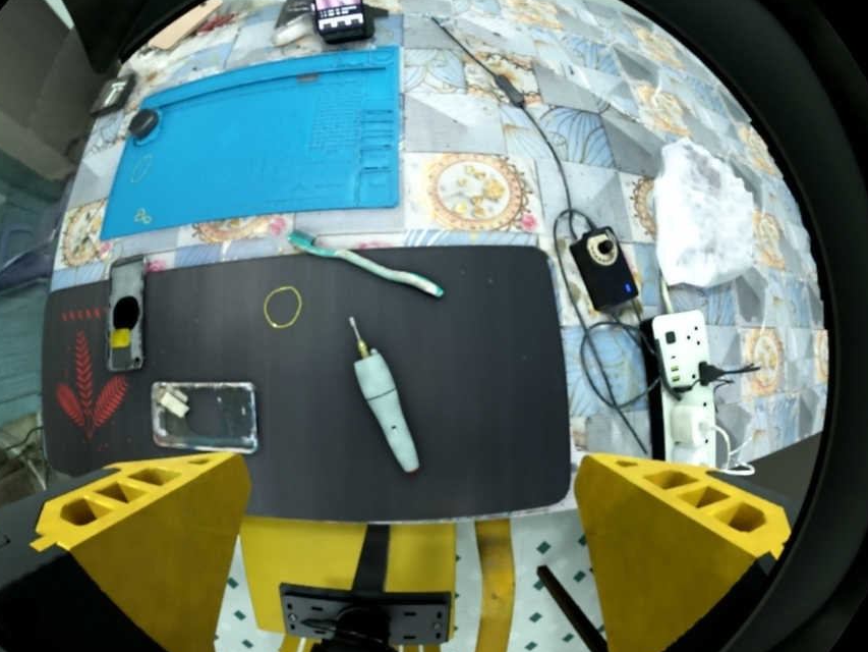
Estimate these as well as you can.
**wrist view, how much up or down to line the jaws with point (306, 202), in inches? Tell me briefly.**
Should be 2.9 inches up.

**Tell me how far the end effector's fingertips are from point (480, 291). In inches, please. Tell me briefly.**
About 12.8 inches from point (480, 291).

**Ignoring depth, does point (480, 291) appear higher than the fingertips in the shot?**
Yes.

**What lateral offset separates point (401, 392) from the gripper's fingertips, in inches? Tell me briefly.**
Probably 0.5 inches to the left.

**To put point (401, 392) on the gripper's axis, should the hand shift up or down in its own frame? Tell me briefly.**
You'd move down.

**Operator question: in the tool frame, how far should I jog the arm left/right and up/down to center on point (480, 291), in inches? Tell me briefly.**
It's 3.0 inches to the right and 1.1 inches down.

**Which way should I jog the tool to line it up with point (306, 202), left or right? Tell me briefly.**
I'd say left.

